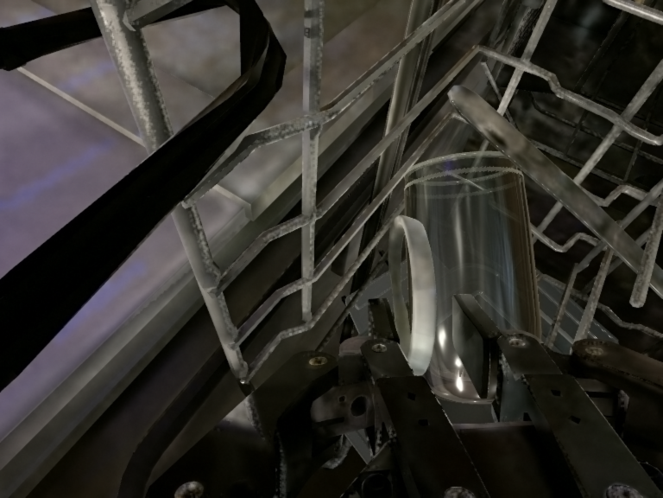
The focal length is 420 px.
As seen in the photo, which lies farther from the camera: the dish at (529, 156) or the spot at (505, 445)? dish at (529, 156)
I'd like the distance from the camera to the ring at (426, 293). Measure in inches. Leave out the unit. 7.4
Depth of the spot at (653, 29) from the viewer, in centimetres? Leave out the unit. 53.0
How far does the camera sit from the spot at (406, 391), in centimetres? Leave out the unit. 9.5
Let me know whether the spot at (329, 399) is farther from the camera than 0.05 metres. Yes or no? Yes
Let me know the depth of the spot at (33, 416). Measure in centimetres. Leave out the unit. 17.8
